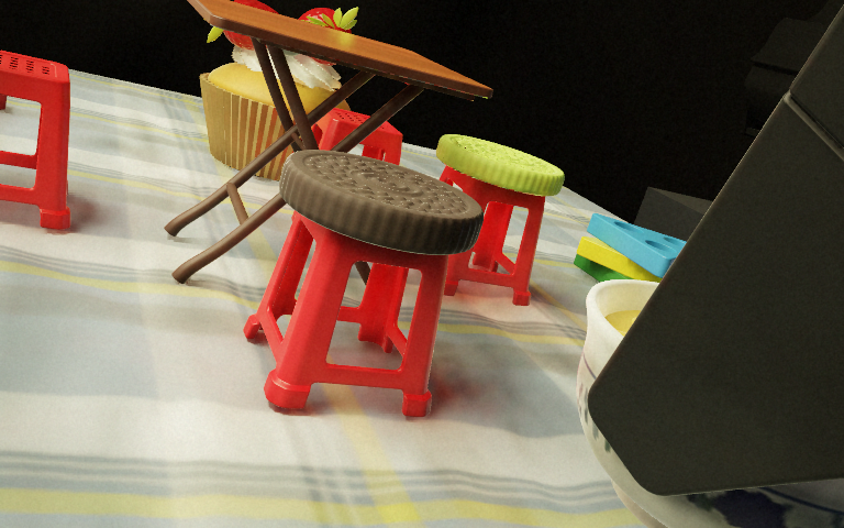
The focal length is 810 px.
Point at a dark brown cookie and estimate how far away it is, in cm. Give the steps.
Position in the image: (446, 221)
Endpoints: (281, 175), (480, 231)
Size in the image = √((480 − 281)² + (231 − 175)²) = 207 px
True size ≈ 4.3 cm
Distance = focal length × true size ÷ size in the image = 810 × 4.3 ÷ 207 = 16.8 cm
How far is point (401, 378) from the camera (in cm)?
18.1
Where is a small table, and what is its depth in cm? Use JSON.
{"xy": [334, 46], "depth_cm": 19.5}
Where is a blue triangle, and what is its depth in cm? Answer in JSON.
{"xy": [635, 249], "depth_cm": 32.3}
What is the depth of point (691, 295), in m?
0.064
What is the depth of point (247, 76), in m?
0.330
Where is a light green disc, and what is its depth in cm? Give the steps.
Position in the image: (504, 168)
Endpoints: (438, 145), (562, 186)
Size in the image = √((562 − 438)² + (186 − 145)²) = 131 px
True size ≈ 4.3 cm
Distance = focal length × true size ÷ size in the image = 810 × 4.3 ÷ 131 = 26.6 cm
